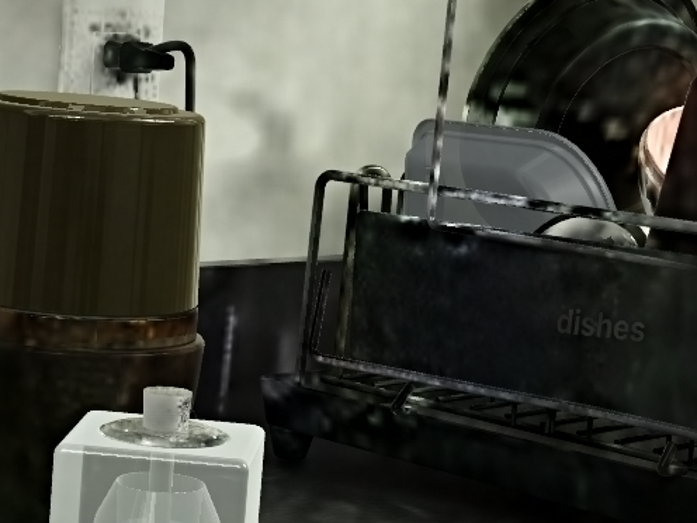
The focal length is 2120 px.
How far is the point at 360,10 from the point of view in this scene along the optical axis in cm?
130.2

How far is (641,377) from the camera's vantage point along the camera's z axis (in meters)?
1.032

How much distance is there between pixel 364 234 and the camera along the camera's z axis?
1.140 metres

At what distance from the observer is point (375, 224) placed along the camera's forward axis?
1135 millimetres

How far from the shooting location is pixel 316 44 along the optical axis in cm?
127.7

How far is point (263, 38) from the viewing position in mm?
1241

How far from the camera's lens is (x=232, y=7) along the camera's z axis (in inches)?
47.98

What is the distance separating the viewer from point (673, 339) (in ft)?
3.345
